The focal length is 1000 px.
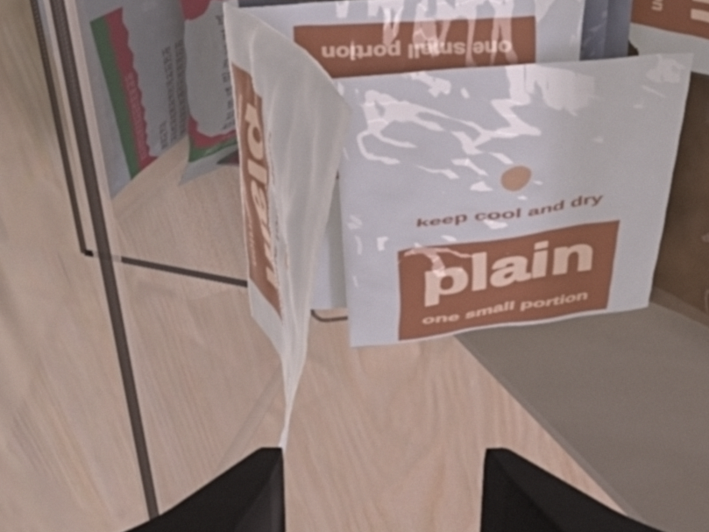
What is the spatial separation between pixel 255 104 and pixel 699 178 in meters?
0.112

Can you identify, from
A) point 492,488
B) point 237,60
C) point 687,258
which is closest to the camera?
point 492,488

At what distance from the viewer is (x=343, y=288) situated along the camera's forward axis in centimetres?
21.0

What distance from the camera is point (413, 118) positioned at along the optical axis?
18.5 centimetres

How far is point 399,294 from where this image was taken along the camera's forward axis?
0.199 m

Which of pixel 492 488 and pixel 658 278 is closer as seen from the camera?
pixel 492 488

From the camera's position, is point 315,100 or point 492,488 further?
point 315,100

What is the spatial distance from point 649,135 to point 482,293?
0.045 m

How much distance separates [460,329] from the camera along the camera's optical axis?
8.29 inches

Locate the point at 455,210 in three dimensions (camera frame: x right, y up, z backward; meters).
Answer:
(0.019, 0.011, -0.193)

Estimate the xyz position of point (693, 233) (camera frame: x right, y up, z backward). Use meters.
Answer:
(0.079, 0.008, -0.233)

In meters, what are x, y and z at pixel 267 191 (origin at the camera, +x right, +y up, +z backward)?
(-0.015, 0.013, -0.176)

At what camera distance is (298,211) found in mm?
155

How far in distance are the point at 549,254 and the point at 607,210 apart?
0.014 m

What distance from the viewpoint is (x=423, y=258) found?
19.7 cm

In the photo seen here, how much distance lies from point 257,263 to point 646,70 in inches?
3.26

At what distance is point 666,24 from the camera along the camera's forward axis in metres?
0.220

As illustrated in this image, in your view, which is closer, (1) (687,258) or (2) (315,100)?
(2) (315,100)

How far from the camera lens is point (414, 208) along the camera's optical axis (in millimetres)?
190

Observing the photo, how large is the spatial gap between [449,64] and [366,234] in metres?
0.035

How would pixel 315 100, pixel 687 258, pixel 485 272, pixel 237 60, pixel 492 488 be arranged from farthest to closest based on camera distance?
pixel 687 258, pixel 485 272, pixel 237 60, pixel 315 100, pixel 492 488

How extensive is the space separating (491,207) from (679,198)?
64 mm

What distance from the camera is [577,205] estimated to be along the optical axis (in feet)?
0.655
